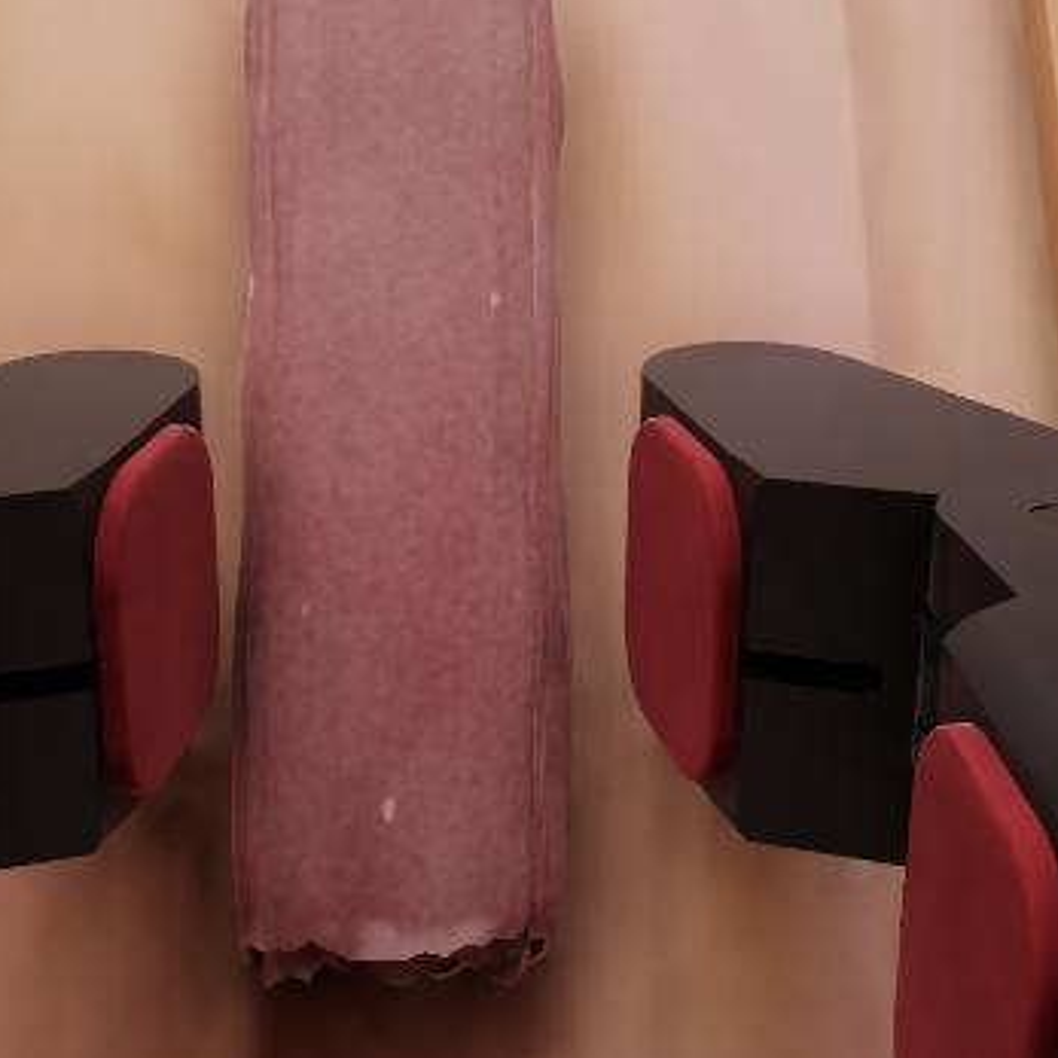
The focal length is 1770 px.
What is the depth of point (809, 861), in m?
0.215
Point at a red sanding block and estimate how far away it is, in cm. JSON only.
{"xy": [358, 291], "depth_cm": 20.9}
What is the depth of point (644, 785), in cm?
21.8
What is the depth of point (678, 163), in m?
0.239
